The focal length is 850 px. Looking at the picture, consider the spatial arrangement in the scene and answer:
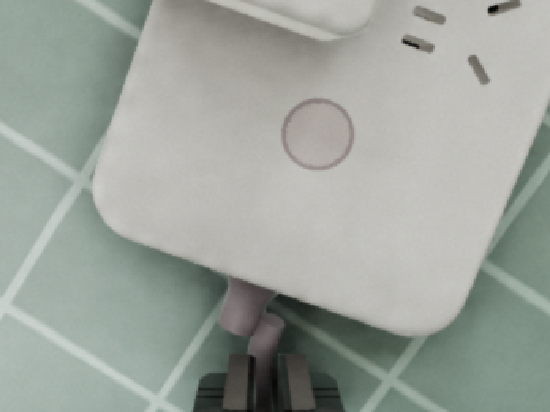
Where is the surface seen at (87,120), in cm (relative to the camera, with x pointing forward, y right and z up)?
(21.4, -4.7, 2.1)

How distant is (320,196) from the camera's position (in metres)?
0.190

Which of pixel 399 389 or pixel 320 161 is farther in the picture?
pixel 399 389

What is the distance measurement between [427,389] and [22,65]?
0.134m

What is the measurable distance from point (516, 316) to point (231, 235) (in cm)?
8.3

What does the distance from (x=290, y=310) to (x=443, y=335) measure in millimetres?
41

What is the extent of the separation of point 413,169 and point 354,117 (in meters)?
0.017

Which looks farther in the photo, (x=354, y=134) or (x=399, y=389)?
(x=399, y=389)

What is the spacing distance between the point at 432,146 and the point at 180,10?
6.2 centimetres

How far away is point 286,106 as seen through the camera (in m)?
0.186

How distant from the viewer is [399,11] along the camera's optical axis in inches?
7.20

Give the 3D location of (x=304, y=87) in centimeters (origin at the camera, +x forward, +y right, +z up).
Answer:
(18.5, 0.6, 2.6)

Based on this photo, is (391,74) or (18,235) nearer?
(391,74)

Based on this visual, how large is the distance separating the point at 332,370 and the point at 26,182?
93mm

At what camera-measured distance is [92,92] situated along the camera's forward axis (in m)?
0.213

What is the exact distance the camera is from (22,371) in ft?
0.739

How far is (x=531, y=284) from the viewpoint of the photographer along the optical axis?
0.223 m

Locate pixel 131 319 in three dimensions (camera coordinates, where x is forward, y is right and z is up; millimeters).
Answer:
(223, -37, -30)

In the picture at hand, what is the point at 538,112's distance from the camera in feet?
0.615

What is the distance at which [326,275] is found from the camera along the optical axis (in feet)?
0.633

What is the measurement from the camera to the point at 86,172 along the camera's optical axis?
21.6cm
